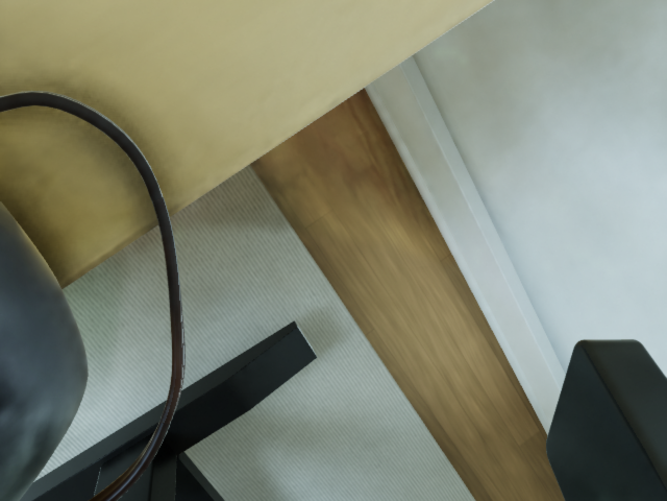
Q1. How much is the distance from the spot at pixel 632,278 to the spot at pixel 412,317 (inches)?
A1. It comes to 20.2 inches.

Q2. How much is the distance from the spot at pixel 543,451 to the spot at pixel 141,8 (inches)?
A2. It comes to 52.0 inches.

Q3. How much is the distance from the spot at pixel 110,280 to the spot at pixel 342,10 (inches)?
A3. It comes to 33.2 inches.

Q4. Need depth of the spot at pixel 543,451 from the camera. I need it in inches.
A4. The spot at pixel 543,451 sits about 48.3 inches away.

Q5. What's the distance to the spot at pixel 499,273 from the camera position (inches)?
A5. I'd say 34.3 inches.

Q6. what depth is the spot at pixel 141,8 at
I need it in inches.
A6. 4.2 inches or so.

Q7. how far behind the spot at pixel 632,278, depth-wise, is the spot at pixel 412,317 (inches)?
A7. Approximately 18.9 inches.

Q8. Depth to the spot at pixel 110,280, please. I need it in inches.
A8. Approximately 34.5 inches.

